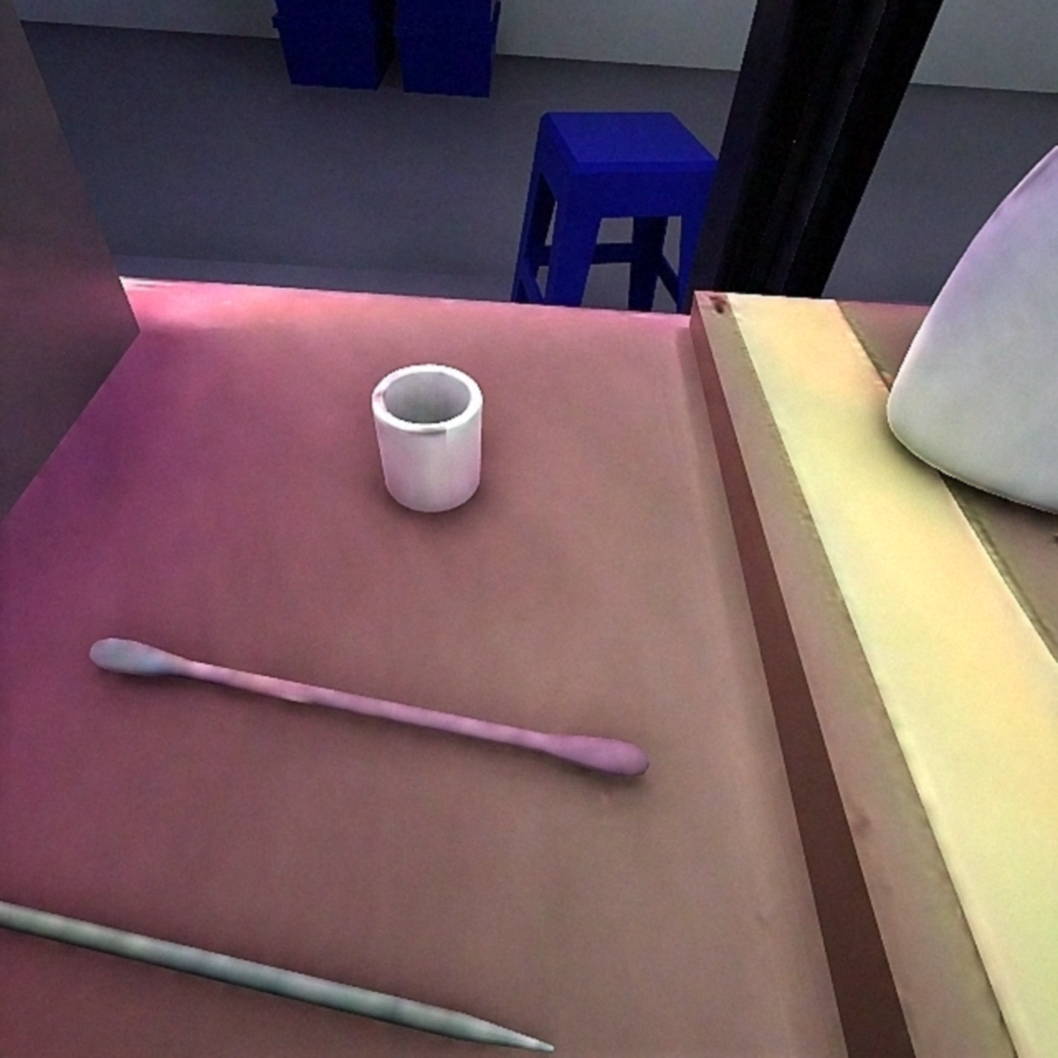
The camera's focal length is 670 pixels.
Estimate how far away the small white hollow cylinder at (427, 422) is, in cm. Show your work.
True span ≈ 2.3 cm
Edge pixels: (427, 365), (427, 512)
Span in pixels = 512 − 365 = 147 px
Depth = focal length × true span / span in pixels = 670 × 2.3 / 147 = 10.5 cm
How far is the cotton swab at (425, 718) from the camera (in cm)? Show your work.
True span ≈ 7.1 cm
Edge pixels: (91, 648), (649, 765)
Span in pixels = √((649 − 91)² + (765 − 648)²) = 570 px
Depth = focal length × true span / span in pixels = 670 × 7.1 / 570 = 8.3 cm
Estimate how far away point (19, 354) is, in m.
0.10
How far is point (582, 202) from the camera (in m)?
1.10
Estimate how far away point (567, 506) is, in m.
0.11
